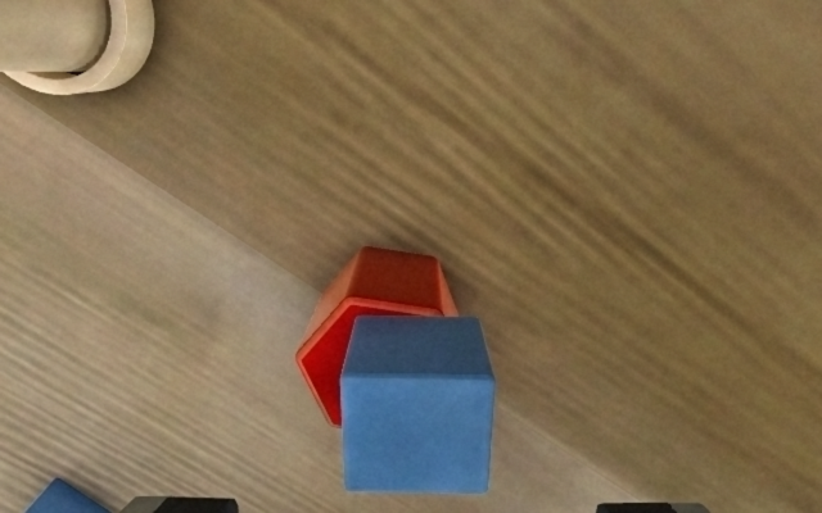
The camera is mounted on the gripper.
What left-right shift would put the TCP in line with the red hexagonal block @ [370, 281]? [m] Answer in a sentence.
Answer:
Seen from the wrist camera, the red hexagonal block @ [370, 281] is offset from the fingertips by 0.012 m left.
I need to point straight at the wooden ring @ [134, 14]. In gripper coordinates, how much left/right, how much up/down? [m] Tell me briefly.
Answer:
The gripper should go 0.070 m left and 0.100 m up.
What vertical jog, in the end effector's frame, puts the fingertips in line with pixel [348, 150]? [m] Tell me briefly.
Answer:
Move the gripper 0.069 m up.
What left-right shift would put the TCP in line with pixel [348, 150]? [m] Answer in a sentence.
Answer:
Seen from the wrist camera, pixel [348, 150] is offset from the fingertips by 0.020 m left.
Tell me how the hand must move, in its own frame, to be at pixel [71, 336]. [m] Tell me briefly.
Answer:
It's 0.113 m left, 0.012 m up and 0.089 m forward.
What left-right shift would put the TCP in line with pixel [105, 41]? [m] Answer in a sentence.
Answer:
Seen from the wrist camera, pixel [105, 41] is offset from the fingertips by 0.078 m left.
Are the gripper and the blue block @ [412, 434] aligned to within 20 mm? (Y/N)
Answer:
Y
